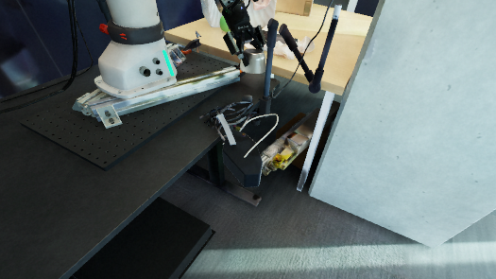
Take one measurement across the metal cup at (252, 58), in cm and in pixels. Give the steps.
Physical span ≈ 7.7 cm
Endpoints: (252, 48), (252, 73)
Span in the image = 73 - 48 = 25 px
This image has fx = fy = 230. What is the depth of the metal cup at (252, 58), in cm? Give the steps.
Distance = focal length · physical span / span in the image = 230 · 7.7 / 25 = 70.8 cm
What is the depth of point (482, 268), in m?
1.235
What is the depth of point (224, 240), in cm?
119.1
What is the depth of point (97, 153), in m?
0.529
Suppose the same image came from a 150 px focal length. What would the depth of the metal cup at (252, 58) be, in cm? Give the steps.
Distance = focal length · physical span / span in the image = 150 · 7.7 / 25 = 46.2 cm
